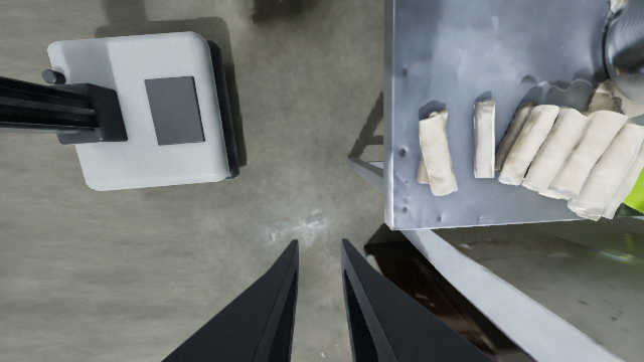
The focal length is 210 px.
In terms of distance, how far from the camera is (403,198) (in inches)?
11.76

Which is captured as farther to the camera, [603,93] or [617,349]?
[603,93]

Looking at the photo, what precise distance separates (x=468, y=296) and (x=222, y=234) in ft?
3.027

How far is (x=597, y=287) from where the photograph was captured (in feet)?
1.156

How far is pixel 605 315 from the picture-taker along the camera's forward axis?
29.8cm

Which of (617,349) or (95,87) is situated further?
(95,87)

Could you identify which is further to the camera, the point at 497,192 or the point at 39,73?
the point at 39,73

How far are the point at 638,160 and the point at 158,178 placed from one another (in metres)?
1.014

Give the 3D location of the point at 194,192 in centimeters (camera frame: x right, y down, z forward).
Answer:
(-55.6, 5.1, 92.6)

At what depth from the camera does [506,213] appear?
30.7 cm

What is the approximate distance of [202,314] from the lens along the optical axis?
3.402 ft

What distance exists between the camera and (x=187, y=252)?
3.203ft

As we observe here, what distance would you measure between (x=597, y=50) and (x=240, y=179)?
3.186 ft

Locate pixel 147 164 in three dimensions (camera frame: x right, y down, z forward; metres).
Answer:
(-0.574, -0.055, 0.696)

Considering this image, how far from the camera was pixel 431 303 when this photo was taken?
0.610 m

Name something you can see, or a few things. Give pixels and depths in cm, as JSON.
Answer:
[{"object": "beige cylindrical roll", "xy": [611, 172], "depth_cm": 23.3}]

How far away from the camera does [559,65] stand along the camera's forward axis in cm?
27.2

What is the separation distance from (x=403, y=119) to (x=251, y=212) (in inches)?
32.47
